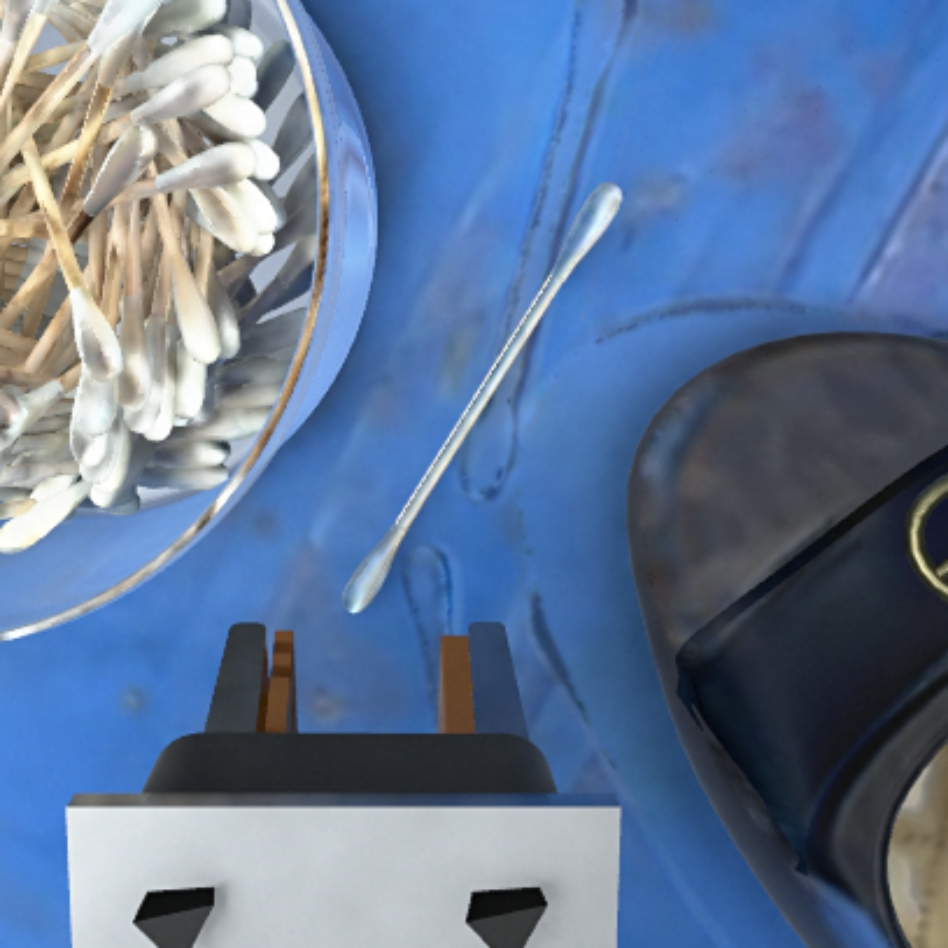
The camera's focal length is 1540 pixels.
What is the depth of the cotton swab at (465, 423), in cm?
21.5
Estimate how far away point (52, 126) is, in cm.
19.7
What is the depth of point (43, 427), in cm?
20.2
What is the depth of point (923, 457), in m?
0.188
